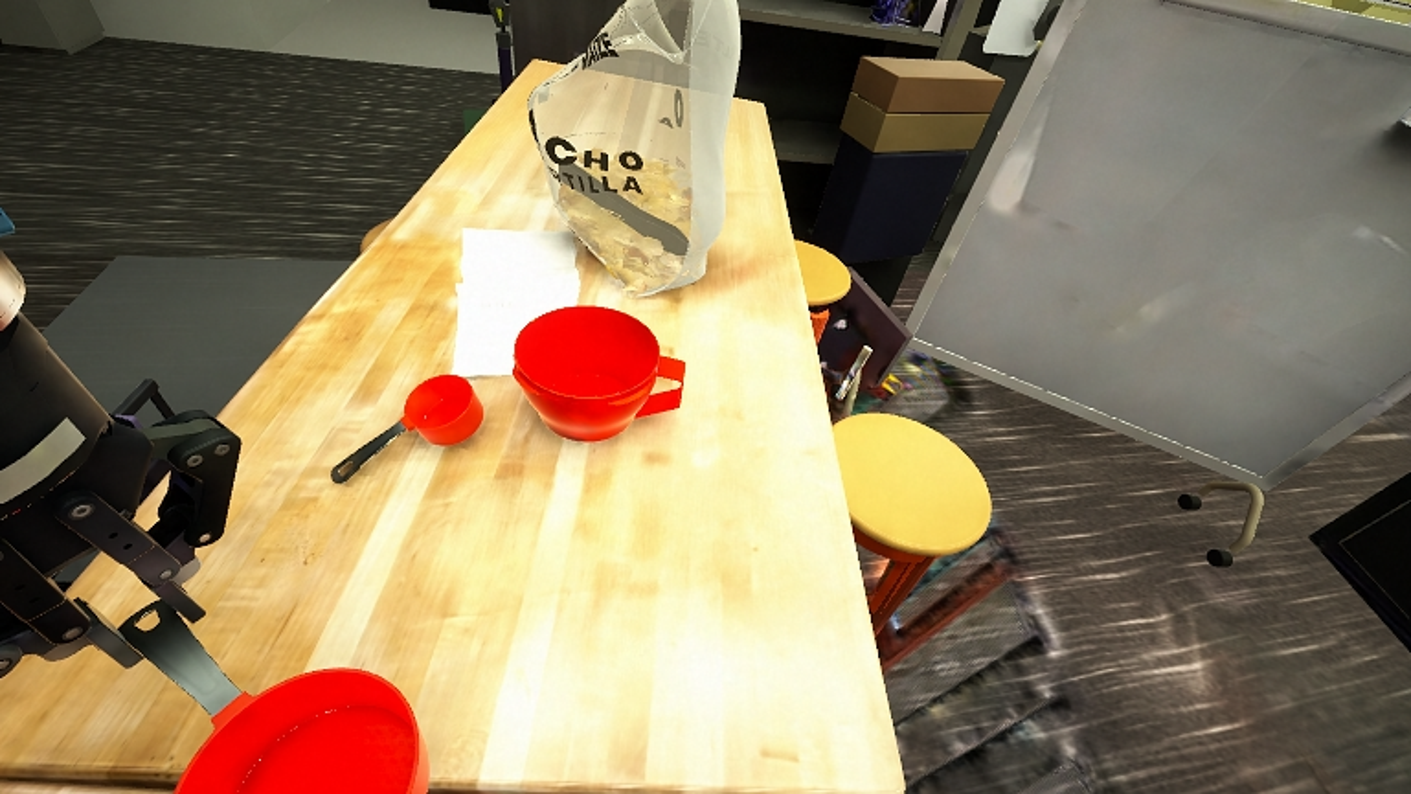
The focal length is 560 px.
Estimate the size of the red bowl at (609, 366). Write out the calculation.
Actual size ≈ 14.0 cm
Edge pixels: (527, 397), (657, 340)
Size in pixels = √((657 − 527)² + (397 − 340)²) = 142 px
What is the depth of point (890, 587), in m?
1.021
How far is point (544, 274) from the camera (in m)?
0.741
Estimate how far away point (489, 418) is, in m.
0.560
